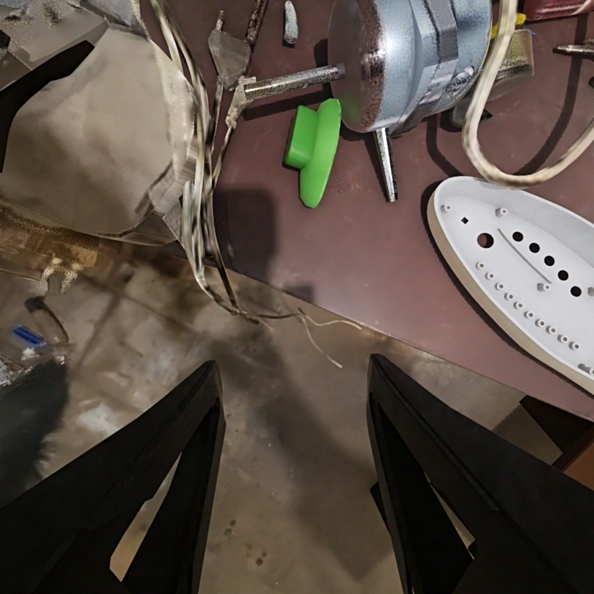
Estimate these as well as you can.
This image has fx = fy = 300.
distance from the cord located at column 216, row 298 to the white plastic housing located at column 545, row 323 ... 24.7 centimeters.
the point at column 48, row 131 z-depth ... 23.4 centimeters.
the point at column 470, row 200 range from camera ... 23.6 centimeters.
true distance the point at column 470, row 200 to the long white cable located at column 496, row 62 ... 8.9 centimeters.
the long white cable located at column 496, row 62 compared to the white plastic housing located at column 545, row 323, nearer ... The long white cable.
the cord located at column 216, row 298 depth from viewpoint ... 24.1 centimeters.
